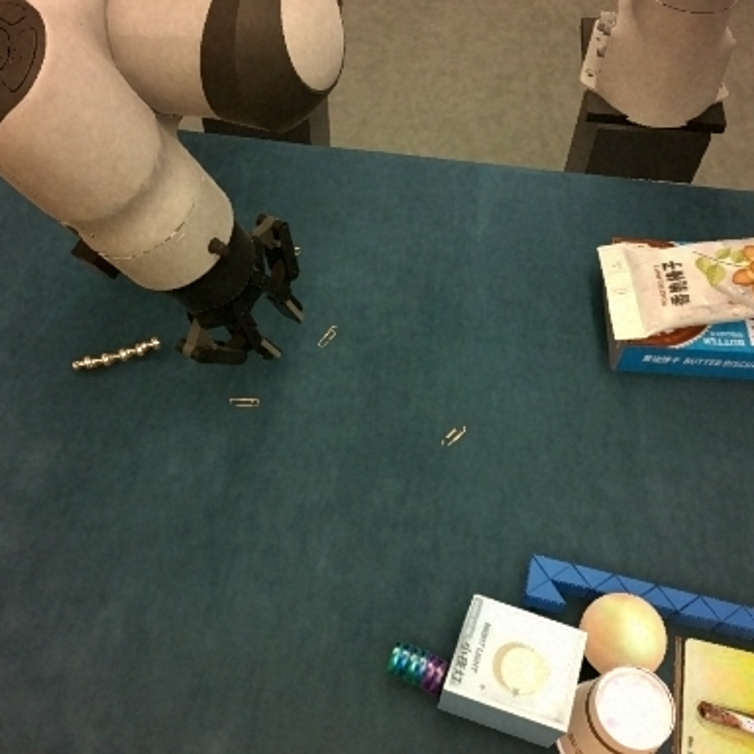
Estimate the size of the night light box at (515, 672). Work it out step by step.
True size ≈ 8.6 cm
Edge pixels: (453, 651), (574, 692)
Size in pixels = √((574 - 453)² + (692 - 651)²) = 128 px
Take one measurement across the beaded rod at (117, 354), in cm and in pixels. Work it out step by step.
True size ≈ 7.9 cm
Edge pixels: (73, 367), (158, 343)
Size in pixels = √((158 - 73)² + (367 - 343)²) = 88 px
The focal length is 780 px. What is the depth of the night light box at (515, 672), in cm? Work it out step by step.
Distance from the camera = focal length × true size / size in pixels = 780 × 8.6 / 128 = 52.4 cm
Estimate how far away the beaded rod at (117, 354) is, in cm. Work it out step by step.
Distance from the camera = focal length × true size / size in pixels = 780 × 7.9 / 88 = 70.0 cm
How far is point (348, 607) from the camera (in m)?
0.624
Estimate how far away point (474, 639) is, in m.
0.548
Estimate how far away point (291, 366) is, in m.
0.748
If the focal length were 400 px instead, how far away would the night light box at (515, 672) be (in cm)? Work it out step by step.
Distance from the camera = focal length × true size / size in pixels = 400 × 8.6 / 128 = 26.9 cm
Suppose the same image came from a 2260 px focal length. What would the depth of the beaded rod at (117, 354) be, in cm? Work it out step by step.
Distance from the camera = focal length × true size / size in pixels = 2260 × 7.9 / 88 = 202.9 cm
